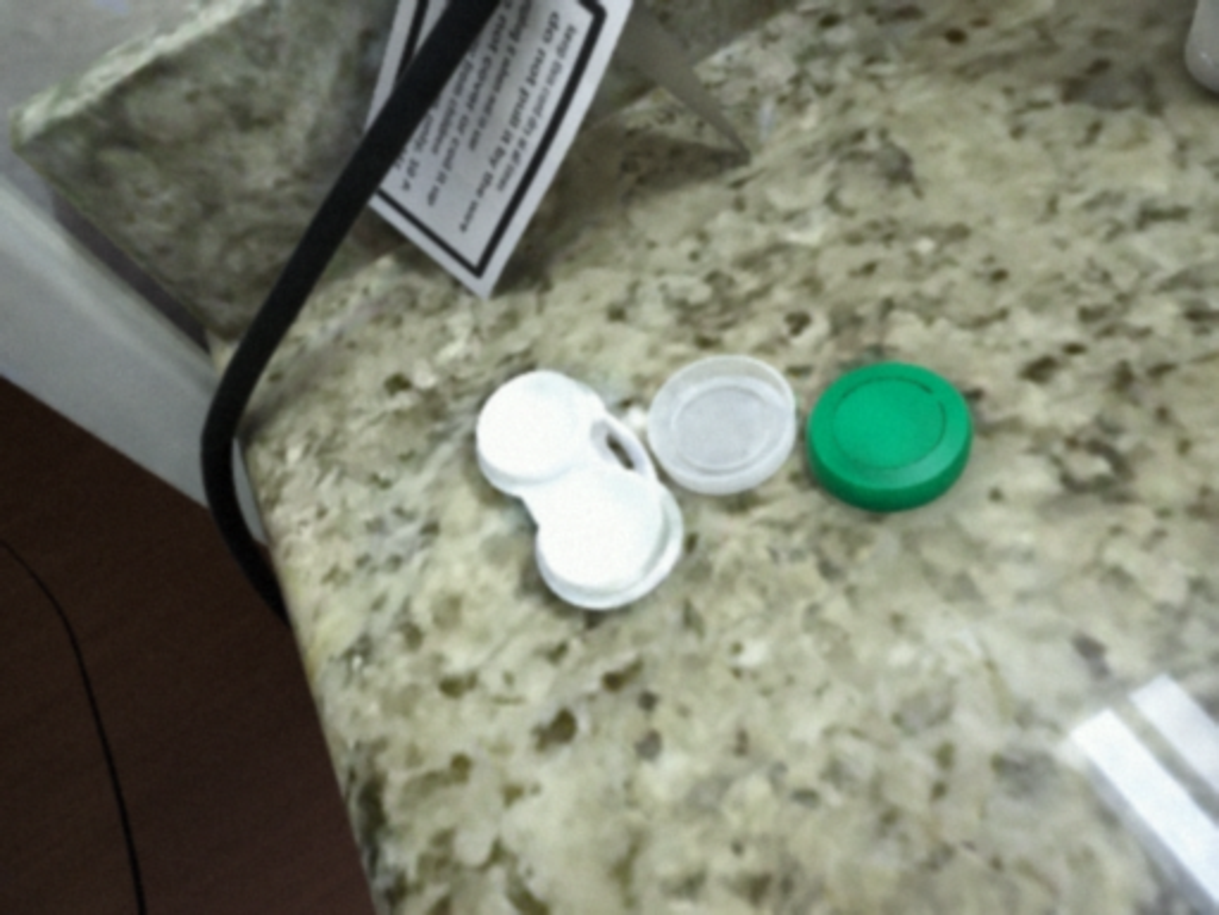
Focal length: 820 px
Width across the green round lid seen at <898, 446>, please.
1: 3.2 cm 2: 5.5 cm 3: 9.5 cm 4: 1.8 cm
1
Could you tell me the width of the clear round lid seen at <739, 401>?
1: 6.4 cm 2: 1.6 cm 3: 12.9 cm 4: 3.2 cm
4
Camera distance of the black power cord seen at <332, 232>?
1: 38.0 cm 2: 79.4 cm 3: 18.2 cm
3
